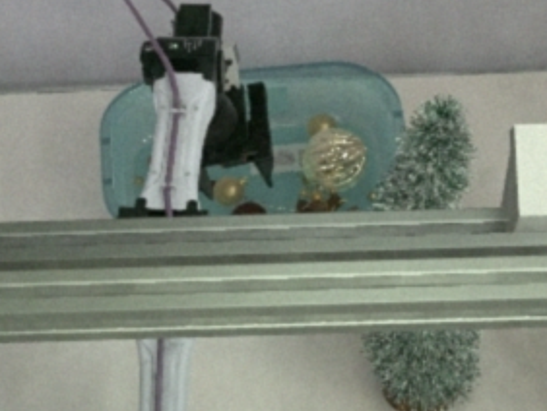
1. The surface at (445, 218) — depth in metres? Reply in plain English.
In this image, the depth of the surface at (445, 218) is roughly 1.12 m.
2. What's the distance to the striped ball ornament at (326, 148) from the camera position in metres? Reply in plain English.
From the look of it, the striped ball ornament at (326, 148) is 2.32 m from the camera.
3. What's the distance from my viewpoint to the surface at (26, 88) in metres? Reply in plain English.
From where the picture was taken, the surface at (26, 88) is about 2.53 m away.
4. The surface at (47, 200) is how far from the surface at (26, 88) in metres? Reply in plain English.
The distance from the surface at (26, 88) to the surface at (47, 200) is 0.22 m.
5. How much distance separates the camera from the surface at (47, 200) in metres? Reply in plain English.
The estimated depth of the surface at (47, 200) from the camera is 2.38 m.
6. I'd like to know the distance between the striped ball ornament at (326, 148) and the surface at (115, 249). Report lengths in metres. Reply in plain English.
The real-world distance between the striped ball ornament at (326, 148) and the surface at (115, 249) is approximately 1.22 m.
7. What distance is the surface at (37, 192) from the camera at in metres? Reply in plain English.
Along the camera's viewing axis, the surface at (37, 192) is 2.39 m out.
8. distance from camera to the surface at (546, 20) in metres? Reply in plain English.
The distance from the camera to the surface at (546, 20) is 2.45 m.
